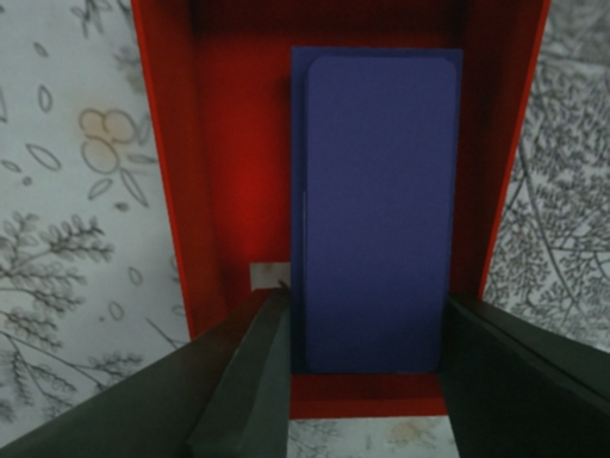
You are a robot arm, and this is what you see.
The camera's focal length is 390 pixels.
est. distance pixel (428, 93) to the purple rectangular toy at pixel (385, 311) (m): 0.040
the purple rectangular toy at pixel (385, 311) camera range (m): 0.074
depth of pixel (226, 10) (m): 0.087
measured depth of pixel (541, 297) (m): 0.126
